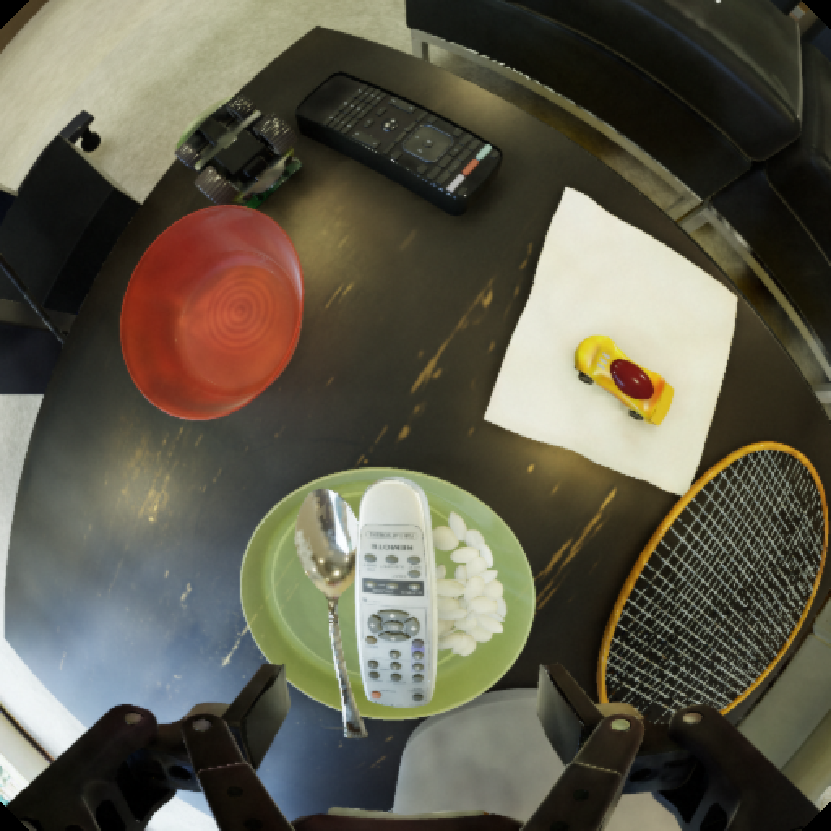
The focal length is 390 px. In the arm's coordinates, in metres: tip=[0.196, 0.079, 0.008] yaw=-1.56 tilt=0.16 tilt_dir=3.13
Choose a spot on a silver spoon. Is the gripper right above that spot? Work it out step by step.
Silver spoon: at (318, 544)
Going straight down, the gripper lands at: (413, 581)
Offset right in the image ≈ -0.059 m
Offset up in the image ≈ 0.010 m
Image right, in the arm's axes = (cos(yaw), sin(yaw)) = (cos(-1.56), sin(-1.56)) = (0.011, -1.000)
Image up, in the arm's axes = (-sin(yaw), cos(yaw)) = (1.000, 0.011)
Move = offset right * image right + offset up * image up = -0.059 * (0.011, -1.000) + 0.010 * (1.000, 0.011) = (0.009, 0.059) m
Target = tip + move = (0.196, 0.079) + (0.009, 0.059) = (0.205, 0.138) m
Length of the move = sqrt(0.009^2 + 0.059^2) = 0.060 m
Lined up (within 0.02 m)? 0.060 >= 0.02, so no
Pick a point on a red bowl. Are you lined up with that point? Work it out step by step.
Red bowl: at (197, 289)
Going straight down, the gripper lands at: (413, 581)
Offset right in the image ≈ -0.146 m
Offset up in the image ≈ 0.175 m
Image right, in the arm's axes = (cos(yaw), sin(yaw)) = (cos(-1.56), sin(-1.56)) = (0.011, -1.000)
Image up, in the arm's axes = (-sin(yaw), cos(yaw)) = (1.000, 0.011)
Move = offset right * image right + offset up * image up = -0.146 * (0.011, -1.000) + 0.175 * (1.000, 0.011) = (0.173, 0.148) m
Target = tip + move = (0.196, 0.079) + (0.173, 0.148) = (0.369, 0.227) m
Length of the move = sqrt(0.173^2 + 0.148^2) = 0.228 m
Lined up (within 0.02 m)? 0.228 >= 0.02, so no
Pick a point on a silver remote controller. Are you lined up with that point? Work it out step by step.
Silver remote controller: at (380, 570)
Going straight down, the gripper lands at: (413, 581)
Offset right in the image ≈ -0.019 m
Offset up in the image ≈ 0.006 m
Image right, in the arm's axes = (cos(yaw), sin(yaw)) = (cos(-1.56), sin(-1.56)) = (0.011, -1.000)
Image up, in the arm's axes = (-sin(yaw), cos(yaw)) = (1.000, 0.011)
Move = offset right * image right + offset up * image up = -0.019 * (0.011, -1.000) + 0.006 * (1.000, 0.011) = (0.006, 0.019) m
Target = tip + move = (0.196, 0.079) + (0.006, 0.019) = (0.202, 0.098) m
Length of the move = sqrt(0.006^2 + 0.019^2) = 0.01992 m
Lined up (within 0.02 m)? 0.01992 < 0.02, so yes
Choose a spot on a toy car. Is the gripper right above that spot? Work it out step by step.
Toy car: at (645, 401)
Going straight down, the gripper lands at: (413, 581)
Offset right in the image ≈ 0.142 m
Offset up in the image ≈ 0.098 m
Image right, in the arm's axes = (cos(yaw), sin(yaw)) = (cos(-1.56), sin(-1.56)) = (0.011, -1.000)
Image up, in the arm's axes = (-sin(yaw), cos(yaw)) = (1.000, 0.011)
Move = offset right * image right + offset up * image up = 0.142 * (0.011, -1.000) + 0.098 * (1.000, 0.011) = (0.100, -0.141) m
Target = tip + move = (0.196, 0.079) + (0.100, -0.141) = (0.296, -0.062) m
Length of the move = sqrt(0.100^2 + (-0.141)^2) = 0.173 m
Lined up (within 0.02 m)? 0.173 >= 0.02, so no
